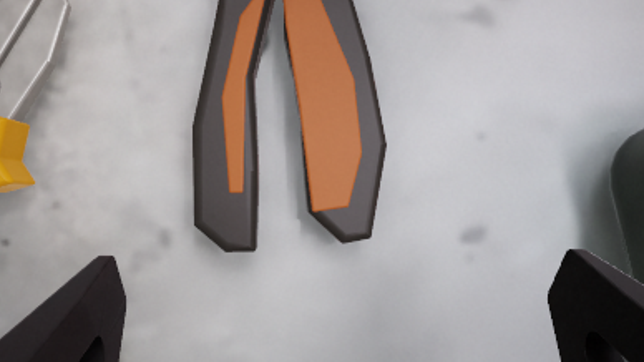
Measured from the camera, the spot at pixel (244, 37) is 159 mm away.
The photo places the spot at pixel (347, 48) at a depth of 161 mm.
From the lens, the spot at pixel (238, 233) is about 158 mm away.
